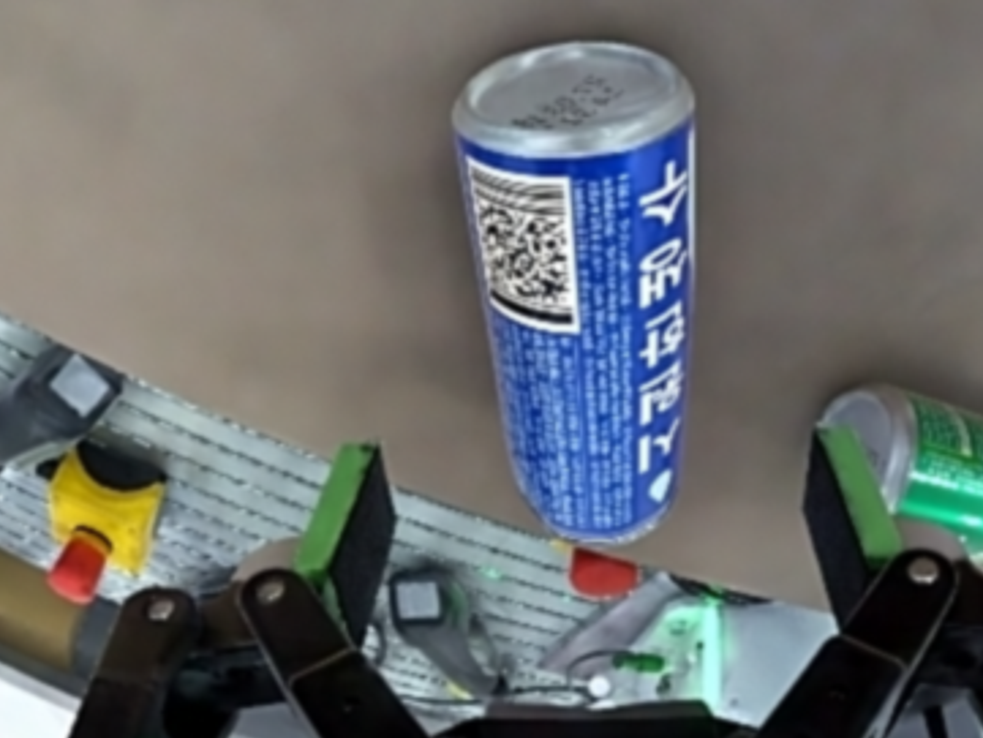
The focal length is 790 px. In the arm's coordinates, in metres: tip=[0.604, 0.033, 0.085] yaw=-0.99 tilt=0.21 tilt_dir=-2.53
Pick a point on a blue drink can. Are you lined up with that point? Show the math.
Blue drink can: at (578, 241)
Where the gripper would land: (595, 379)
Offset right in the picture ≈ -0.002 m
Offset up in the picture ≈ 0.039 m
Picture right, in the arm's axes = (cos(yaw), sin(yaw)) = (cos(-0.99), sin(-0.99)) = (0.549, -0.836)
Picture up, in the arm's axes = (-sin(yaw), cos(yaw)) = (0.836, 0.549)
Move = offset right × picture right + offset up × picture up = -0.002 × (0.549, -0.836) + 0.039 × (0.836, 0.549) = (0.032, 0.023) m
Target = tip + move = (0.604, 0.033) + (0.032, 0.023) = (0.636, 0.056) m
Distance to move = √(0.032² + 0.023²) = 0.039 m
Lined up (within 0.02 m)? 0.039 ≥ 0.02, so no
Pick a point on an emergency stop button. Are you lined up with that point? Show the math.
Emergency stop button: at (83, 496)
Where the gripper would land: (595, 379)
Offset right in the picture ≈ -0.336 m
Offset up in the picture ≈ -0.227 m
Picture right, in the arm's axes = (cos(yaw), sin(yaw)) = (cos(-0.99), sin(-0.99)) = (0.549, -0.836)
Picture up, in the arm's axes = (-sin(yaw), cos(yaw)) = (0.836, 0.549)
Move = offset right × picture right + offset up × picture up = -0.336 × (0.549, -0.836) + (-0.227) × (0.836, 0.549) = (-0.374, 0.156) m
Target = tip + move = (0.604, 0.033) + (-0.374, 0.156) = (0.230, 0.189) m
Distance to move = √((-0.374)² + 0.156²) = 0.405 m
Lined up (within 0.02 m)? 0.405 ≥ 0.02, so no
